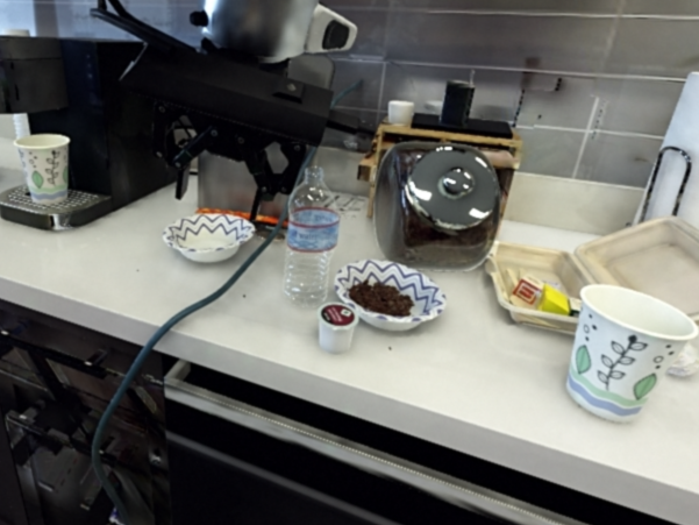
What's the distance from my viewpoint to the clear plastic water bottle @ column 309, row 222 (cm)? Round it. Leave out the unit.
52
Report the depth value at the white patterned paper cup @ column 31, row 150. (Unit: cm) Round it. Leave out the unit.
60
Please give distance of the clear plastic water bottle @ column 309, row 222 from the white patterned paper cup @ column 31, row 150. (Unit: cm) Round it. Leave out the unit.
52
